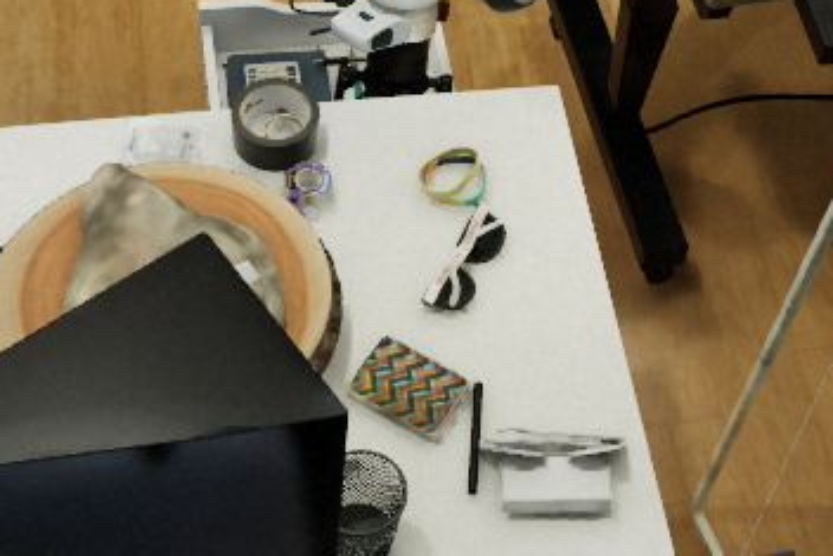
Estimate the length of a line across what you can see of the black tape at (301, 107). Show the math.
Real size ≈ 10.8 cm
Edges: (274, 78), (274, 172)
Apparent size = 172 - 78 = 94 px
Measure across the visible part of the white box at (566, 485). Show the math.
Real size ≈ 11.0 cm
Edges: (499, 485), (609, 485)
Apparent size = 609 - 499 = 110 px
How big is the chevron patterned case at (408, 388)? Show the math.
Real size ≈ 10.6 cm
Edges: (364, 364), (453, 413)
Apparent size = sqrt((453 - 364)^2 + (413 - 364)^2) = 102 px
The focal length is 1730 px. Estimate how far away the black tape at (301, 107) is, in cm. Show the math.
Distance = focal length * real size / apparent size = 1730 * 10.8 / 94 = 198.8 cm
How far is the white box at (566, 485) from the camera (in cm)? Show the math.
Distance = focal length * real size / apparent size = 1730 * 11.0 / 110 = 173.0 cm
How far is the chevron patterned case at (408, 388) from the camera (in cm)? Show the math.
Distance = focal length * real size / apparent size = 1730 * 10.6 / 102 = 179.8 cm
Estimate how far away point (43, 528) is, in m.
1.31
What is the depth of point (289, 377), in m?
1.30
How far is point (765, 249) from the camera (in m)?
2.91
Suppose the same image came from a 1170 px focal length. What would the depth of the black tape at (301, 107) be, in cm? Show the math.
Distance = focal length * real size / apparent size = 1170 * 10.8 / 94 = 134.4 cm
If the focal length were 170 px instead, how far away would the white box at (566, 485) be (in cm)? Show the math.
Distance = focal length * real size / apparent size = 170 * 11.0 / 110 = 17.0 cm
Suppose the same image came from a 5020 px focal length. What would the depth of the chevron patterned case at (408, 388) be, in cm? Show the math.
Distance = focal length * real size / apparent size = 5020 * 10.6 / 102 = 521.7 cm
